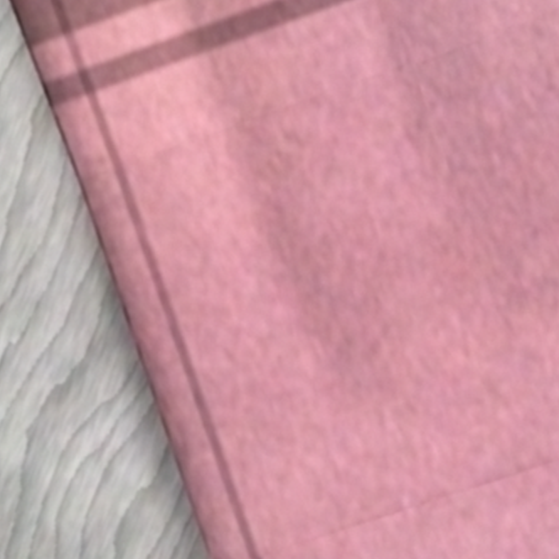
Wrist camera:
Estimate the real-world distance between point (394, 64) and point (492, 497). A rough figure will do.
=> 0.08 m
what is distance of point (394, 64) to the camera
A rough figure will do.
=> 0.22 m
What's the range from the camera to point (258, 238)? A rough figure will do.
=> 0.23 m
